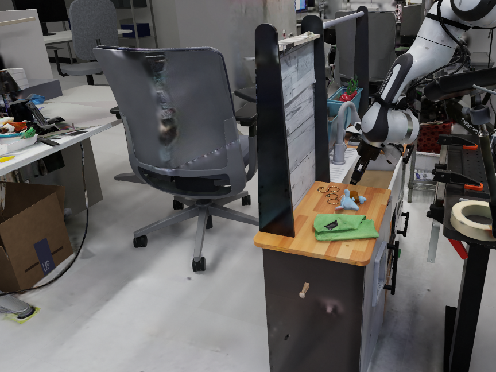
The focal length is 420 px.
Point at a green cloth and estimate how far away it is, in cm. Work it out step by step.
Pixel: (337, 231)
Opposite edges: (315, 227), (374, 225)
Span in pixels = √((374 − 315)² + (227 − 225)²) = 59 px
Physical span ≈ 15.6 cm
Distance = focal length × physical span / span in pixels = 420 × 15.6 / 59 = 111.1 cm
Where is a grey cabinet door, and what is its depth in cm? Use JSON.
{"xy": [372, 282], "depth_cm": 116.4}
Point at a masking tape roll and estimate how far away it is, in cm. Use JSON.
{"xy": [460, 207], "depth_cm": 83.7}
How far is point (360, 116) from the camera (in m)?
1.95
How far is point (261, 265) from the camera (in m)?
1.90
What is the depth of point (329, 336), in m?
1.15
